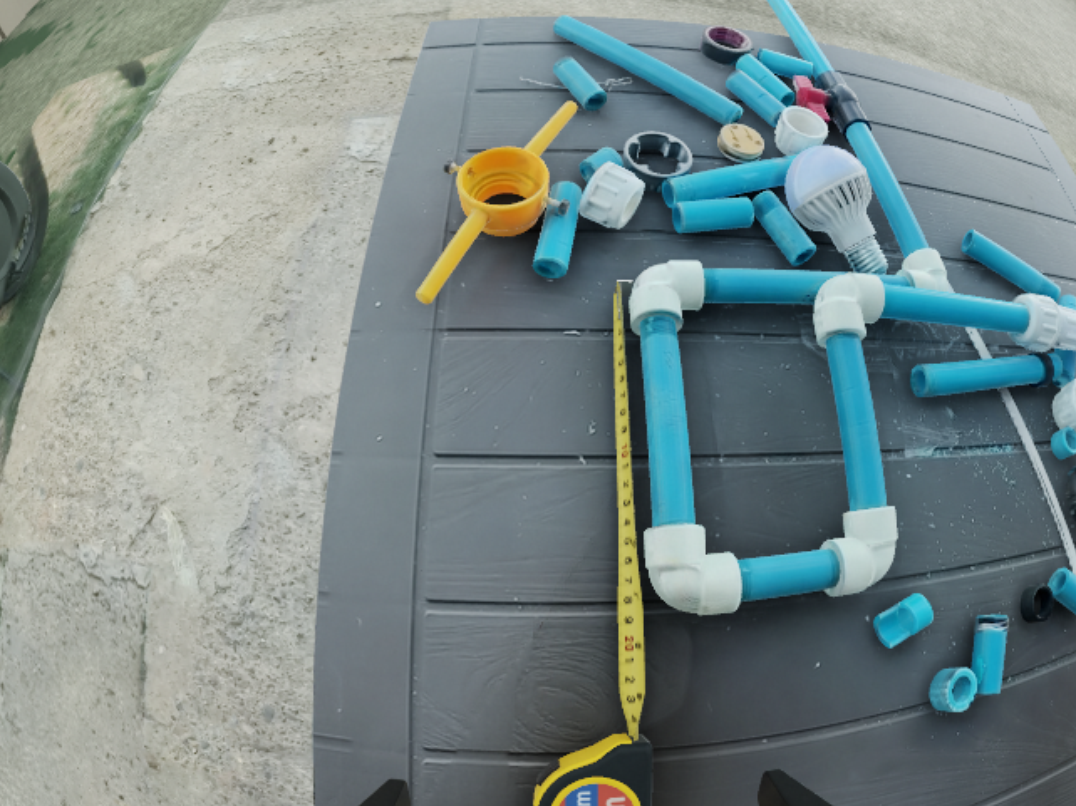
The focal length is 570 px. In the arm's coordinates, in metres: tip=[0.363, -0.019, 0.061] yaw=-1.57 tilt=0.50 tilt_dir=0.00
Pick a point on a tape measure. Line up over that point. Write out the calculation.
Tape measure: at (599, 788)
Spot straight below the gripper: (567, 710)
Offset right in the image ≈ 0.013 m
Offset up in the image ≈ -0.033 m
Image right, in the arm's axes = (cos(yaw), sin(yaw)) = (cos(-1.57), sin(-1.57)) = (0.001, -1.000)
Image up, in the arm's axes = (-sin(yaw), cos(yaw)) = (1.000, 0.001)
Move = offset right × image right + offset up × image up = 0.013 × (0.001, -1.000) + (-0.033) × (1.000, 0.001) = (-0.033, -0.013) m
Target = tip + move = (0.363, -0.019) + (-0.033, -0.013) = (0.330, -0.032) m
Distance to move = √((-0.033)² + (-0.013)²) = 0.035 m
Lined up before the move (within 0.02 m)? 0.035 ≥ 0.02, so no
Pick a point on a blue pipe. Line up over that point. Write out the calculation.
Blue pipe: at (555, 247)
Spot straight below the gripper: (567, 710)
Offset right in the image ≈ -0.006 m
Offset up in the image ≈ 0.260 m
Image right, in the arm's axes = (cos(yaw), sin(yaw)) = (cos(-1.57), sin(-1.57)) = (0.001, -1.000)
Image up, in the arm's axes = (-sin(yaw), cos(yaw)) = (1.000, 0.001)
Move = offset right × image right + offset up × image up = -0.006 × (0.001, -1.000) + 0.260 × (1.000, 0.001) = (0.260, 0.006) m
Target = tip + move = (0.363, -0.019) + (0.260, 0.006) = (0.623, -0.013) m
Distance to move = √(0.260² + 0.006²) = 0.260 m
Lined up before the move (within 0.02 m)? 0.260 ≥ 0.02, so no
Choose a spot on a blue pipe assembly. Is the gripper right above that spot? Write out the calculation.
Blue pipe assembly: at (838, 558)
Spot straight below the gripper: (567, 710)
Offset right in the image ≈ 0.137 m
Offset up in the image ≈ 0.069 m
Image right, in the arm's axes = (cos(yaw), sin(yaw)) = (cos(-1.57), sin(-1.57)) = (0.001, -1.000)
Image up, in the arm's axes = (-sin(yaw), cos(yaw)) = (1.000, 0.001)
Move = offset right × image right + offset up × image up = 0.137 × (0.001, -1.000) + 0.069 × (1.000, 0.001) = (0.069, -0.137) m
Target = tip + move = (0.363, -0.019) + (0.069, -0.137) = (0.432, -0.156) m
Distance to move = √(0.069² + (-0.137)²) = 0.153 m
Lined up (within 0.02 m)? 0.153 ≥ 0.02, so no
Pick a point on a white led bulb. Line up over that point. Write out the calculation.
White led bulb: at (820, 190)
Spot straight below the gripper: (567, 710)
Offset right in the image ≈ 0.166 m
Offset up in the image ≈ 0.296 m
Image right, in the arm's axes = (cos(yaw), sin(yaw)) = (cos(-1.57), sin(-1.57)) = (0.001, -1.000)
Image up, in the arm's axes = (-sin(yaw), cos(yaw)) = (1.000, 0.001)
Move = offset right × image right + offset up × image up = 0.166 × (0.001, -1.000) + 0.296 × (1.000, 0.001) = (0.296, -0.166) m
Target = tip + move = (0.363, -0.019) + (0.296, -0.166) = (0.659, -0.185) m
Distance to move = √(0.296² + (-0.166)²) = 0.339 m
Lined up before the move (within 0.02 m)? 0.339 ≥ 0.02, so no
